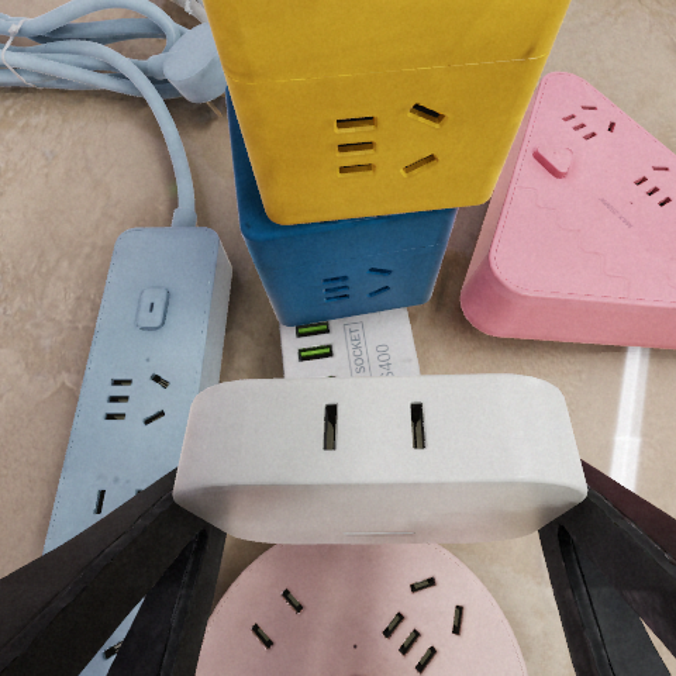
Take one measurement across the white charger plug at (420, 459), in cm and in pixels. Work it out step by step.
Physical span ≈ 5.8 cm
Edges: (179, 465), (578, 456)
Span in pixels = √((578 − 179)² + (465 − 456)²) = 399 px
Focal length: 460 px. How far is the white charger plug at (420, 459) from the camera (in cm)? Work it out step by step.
Depth = focal length × physical span / span in pixels = 460 × 5.8 / 399 = 6.7 cm
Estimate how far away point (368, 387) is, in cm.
7.0
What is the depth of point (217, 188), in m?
0.24
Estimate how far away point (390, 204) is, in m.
0.12
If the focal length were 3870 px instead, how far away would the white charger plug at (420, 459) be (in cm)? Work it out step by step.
Depth = focal length × physical span / span in pixels = 3870 × 5.8 / 399 = 56.3 cm
